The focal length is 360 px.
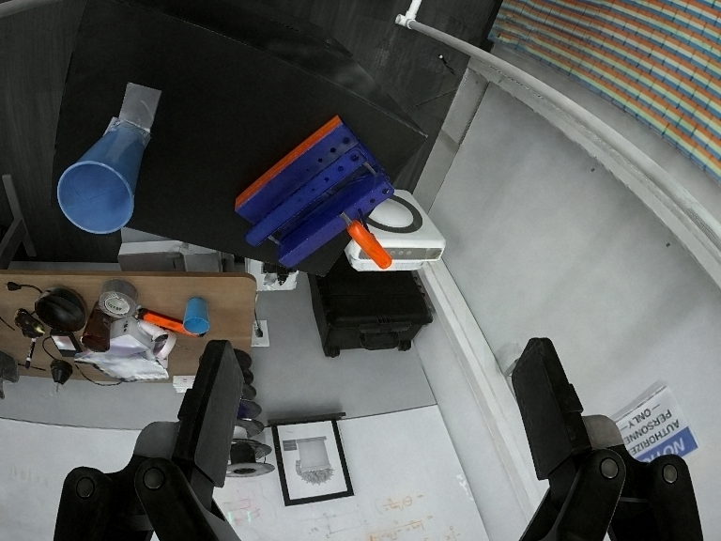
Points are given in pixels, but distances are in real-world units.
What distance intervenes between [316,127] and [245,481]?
121.3 centimetres

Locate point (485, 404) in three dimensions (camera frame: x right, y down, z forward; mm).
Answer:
(482, 514, 1276)

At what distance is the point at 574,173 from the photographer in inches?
42.04

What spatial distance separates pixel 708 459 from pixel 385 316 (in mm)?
1331

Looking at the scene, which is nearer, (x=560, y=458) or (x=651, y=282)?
(x=560, y=458)

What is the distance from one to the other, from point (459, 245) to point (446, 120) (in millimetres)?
597

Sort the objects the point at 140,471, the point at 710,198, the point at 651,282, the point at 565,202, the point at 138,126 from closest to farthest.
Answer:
the point at 140,471, the point at 138,126, the point at 710,198, the point at 651,282, the point at 565,202

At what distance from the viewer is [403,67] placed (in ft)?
4.361

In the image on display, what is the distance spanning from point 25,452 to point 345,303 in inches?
59.08

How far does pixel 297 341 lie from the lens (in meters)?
1.638

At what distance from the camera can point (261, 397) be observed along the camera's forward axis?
1.384 meters

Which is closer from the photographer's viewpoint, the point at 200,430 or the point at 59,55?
the point at 200,430

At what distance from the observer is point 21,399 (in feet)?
3.133

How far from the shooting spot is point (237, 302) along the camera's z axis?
3.387ft

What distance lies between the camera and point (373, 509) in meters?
1.167

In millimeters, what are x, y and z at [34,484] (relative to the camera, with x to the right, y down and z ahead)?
(-1187, 777, 772)

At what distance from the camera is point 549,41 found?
0.911 metres
